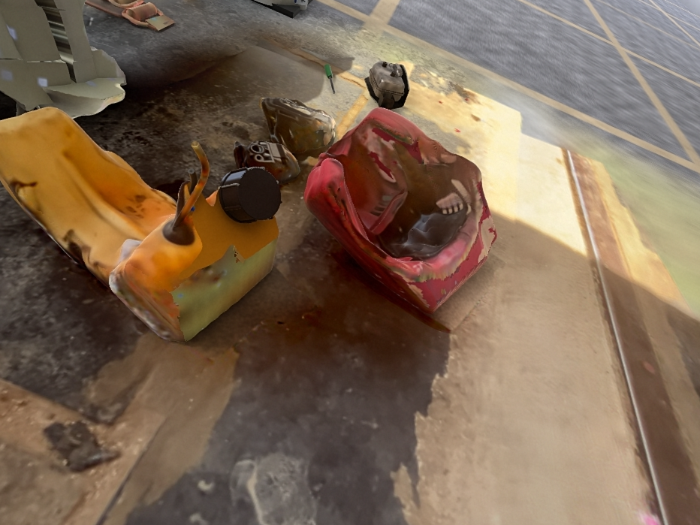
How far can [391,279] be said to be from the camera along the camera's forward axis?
395 millimetres

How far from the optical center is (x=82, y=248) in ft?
1.079

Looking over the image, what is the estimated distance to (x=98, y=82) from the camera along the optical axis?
458 millimetres

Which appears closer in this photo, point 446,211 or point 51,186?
point 51,186

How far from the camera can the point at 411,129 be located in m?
0.413

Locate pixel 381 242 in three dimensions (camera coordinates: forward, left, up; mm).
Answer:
(442, -39, 24)

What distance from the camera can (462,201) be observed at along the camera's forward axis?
44.0 centimetres

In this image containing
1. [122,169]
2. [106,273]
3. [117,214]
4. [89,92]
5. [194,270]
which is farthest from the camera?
[89,92]

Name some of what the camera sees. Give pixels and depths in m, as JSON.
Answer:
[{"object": "red engine cover", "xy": [404, 187], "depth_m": 0.486}, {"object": "orange fuel tank", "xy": [71, 174], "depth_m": 0.335}]

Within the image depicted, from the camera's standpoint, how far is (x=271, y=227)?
13.77 inches

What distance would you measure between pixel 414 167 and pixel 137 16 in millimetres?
532

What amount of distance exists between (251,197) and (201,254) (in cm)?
6.1

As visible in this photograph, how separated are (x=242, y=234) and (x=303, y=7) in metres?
0.743

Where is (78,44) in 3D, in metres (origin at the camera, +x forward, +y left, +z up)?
(0.423, 0.308, 0.249)

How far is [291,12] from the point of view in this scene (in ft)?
2.592

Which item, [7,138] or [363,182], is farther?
[363,182]

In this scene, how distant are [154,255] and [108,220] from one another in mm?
102

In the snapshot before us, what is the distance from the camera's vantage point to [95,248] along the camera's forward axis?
0.326 meters
